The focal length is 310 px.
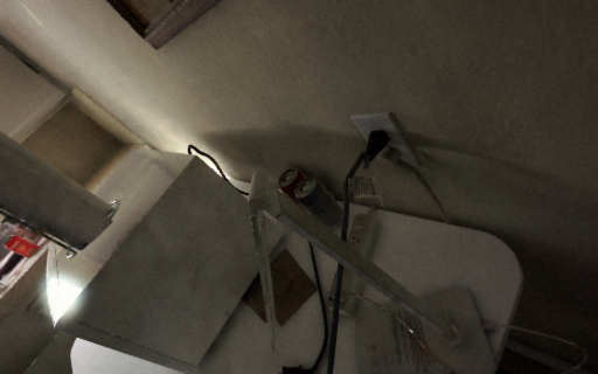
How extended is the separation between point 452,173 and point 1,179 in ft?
2.190

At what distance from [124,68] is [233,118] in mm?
382

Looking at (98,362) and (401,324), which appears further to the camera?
(98,362)

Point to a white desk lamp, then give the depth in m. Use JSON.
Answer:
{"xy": [468, 346], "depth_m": 0.422}

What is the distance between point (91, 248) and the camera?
25.54 inches

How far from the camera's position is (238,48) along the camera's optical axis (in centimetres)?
49.3

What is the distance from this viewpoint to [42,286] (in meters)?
1.390

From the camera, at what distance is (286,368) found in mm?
548

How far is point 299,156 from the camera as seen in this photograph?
0.701 meters

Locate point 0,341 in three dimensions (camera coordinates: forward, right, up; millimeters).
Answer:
(1324, -1263, -655)

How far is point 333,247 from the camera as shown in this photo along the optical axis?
0.944 feet

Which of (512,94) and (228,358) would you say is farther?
(228,358)

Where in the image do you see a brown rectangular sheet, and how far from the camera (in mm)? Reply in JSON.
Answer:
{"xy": [299, 279], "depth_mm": 684}

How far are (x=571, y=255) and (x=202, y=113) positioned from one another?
2.622 ft

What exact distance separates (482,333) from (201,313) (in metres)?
0.527

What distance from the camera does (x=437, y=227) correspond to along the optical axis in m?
0.573

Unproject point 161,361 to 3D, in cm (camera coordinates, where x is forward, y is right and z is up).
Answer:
(63.1, -27.7, -35.2)

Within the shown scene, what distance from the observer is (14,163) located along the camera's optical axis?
0.475 metres

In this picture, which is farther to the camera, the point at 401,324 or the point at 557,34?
the point at 401,324
